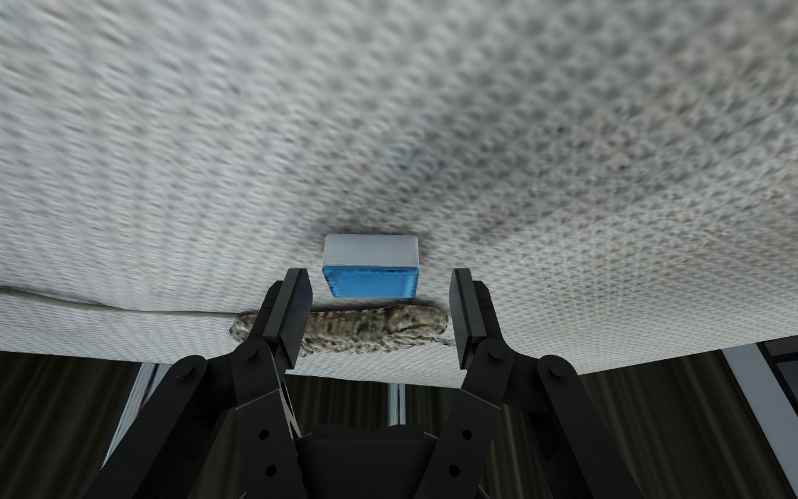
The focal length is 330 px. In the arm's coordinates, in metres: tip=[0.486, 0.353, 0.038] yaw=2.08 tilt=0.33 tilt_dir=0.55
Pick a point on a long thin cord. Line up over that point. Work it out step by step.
Long thin cord: pixel (2, 292)
Where the gripper would land: (380, 275)
Gap right in the picture ≈ -0.234 m
Gap up in the picture ≈ -0.050 m
Picture right, in the arm's axes = (cos(yaw), sin(yaw)) = (cos(2.08), sin(2.08)) = (-0.487, 0.873)
Picture up, in the arm's axes = (-sin(yaw), cos(yaw)) = (-0.873, -0.487)
Move = gap right × picture right + gap up × picture up = -0.234 × (-0.487, 0.873) + (-0.050) × (-0.873, -0.487) = (0.158, -0.180) m
New position = tip + move = (0.486, 0.353) + (0.158, -0.180) = (0.644, 0.173) m
Distance to move = √(0.158² + (-0.180)²) = 0.240 m
Lined up to begin with (within 0.02 m)? 0.240 ≥ 0.02, so no
